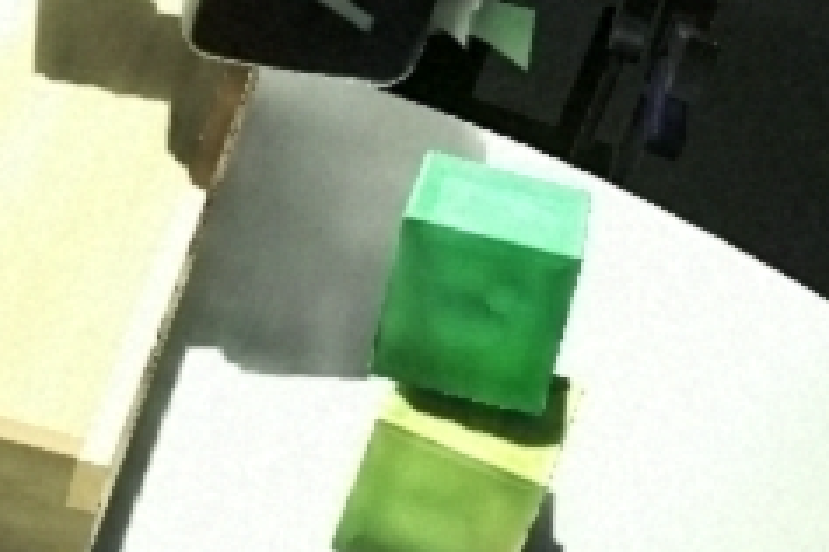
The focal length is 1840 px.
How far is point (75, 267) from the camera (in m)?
0.549
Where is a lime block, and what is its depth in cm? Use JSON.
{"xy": [480, 476], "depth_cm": 53.8}
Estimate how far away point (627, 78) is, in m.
2.500
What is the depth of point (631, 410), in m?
0.664
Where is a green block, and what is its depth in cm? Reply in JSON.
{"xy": [463, 305], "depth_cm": 54.2}
